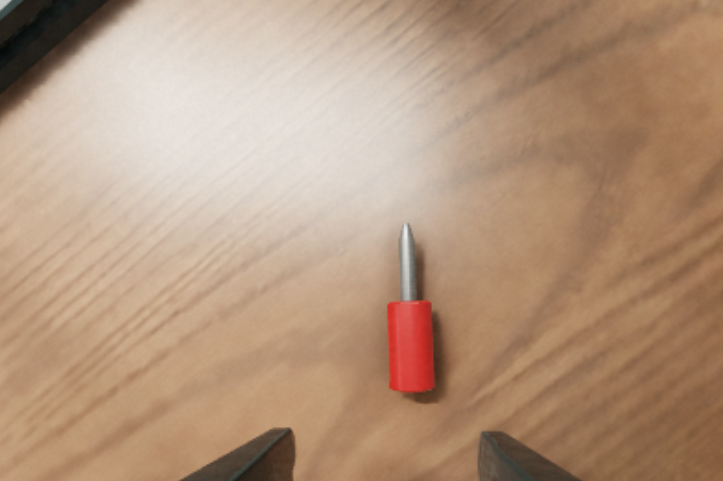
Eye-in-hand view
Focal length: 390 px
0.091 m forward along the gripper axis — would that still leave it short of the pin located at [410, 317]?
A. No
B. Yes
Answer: A. No
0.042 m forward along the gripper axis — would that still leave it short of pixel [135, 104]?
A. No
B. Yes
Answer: B. Yes
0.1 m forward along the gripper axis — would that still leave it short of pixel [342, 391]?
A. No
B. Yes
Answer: A. No
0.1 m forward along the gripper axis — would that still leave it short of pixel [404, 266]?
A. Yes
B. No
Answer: B. No
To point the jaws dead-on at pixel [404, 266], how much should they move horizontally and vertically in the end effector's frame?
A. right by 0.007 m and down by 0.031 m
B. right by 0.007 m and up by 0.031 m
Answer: B. right by 0.007 m and up by 0.031 m
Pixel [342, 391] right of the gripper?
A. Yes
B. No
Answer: B. No
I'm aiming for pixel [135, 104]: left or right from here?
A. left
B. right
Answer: A. left
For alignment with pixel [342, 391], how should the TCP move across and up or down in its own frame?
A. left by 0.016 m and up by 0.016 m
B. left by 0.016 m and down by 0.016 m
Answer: B. left by 0.016 m and down by 0.016 m
